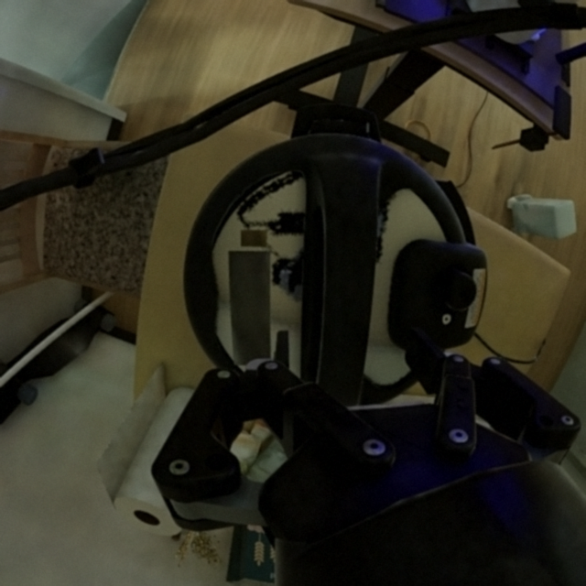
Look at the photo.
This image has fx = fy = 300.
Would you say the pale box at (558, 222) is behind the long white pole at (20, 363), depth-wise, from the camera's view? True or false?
True.
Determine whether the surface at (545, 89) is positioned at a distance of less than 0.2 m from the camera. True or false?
False.
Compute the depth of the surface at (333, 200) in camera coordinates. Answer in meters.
The depth is 0.174 m.
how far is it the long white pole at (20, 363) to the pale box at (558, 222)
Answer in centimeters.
I'd say 195.0 cm.
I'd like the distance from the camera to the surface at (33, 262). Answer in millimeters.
Roughly 697 mm from the viewpoint.
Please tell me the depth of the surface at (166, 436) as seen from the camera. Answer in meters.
Somewhere near 0.418 m.
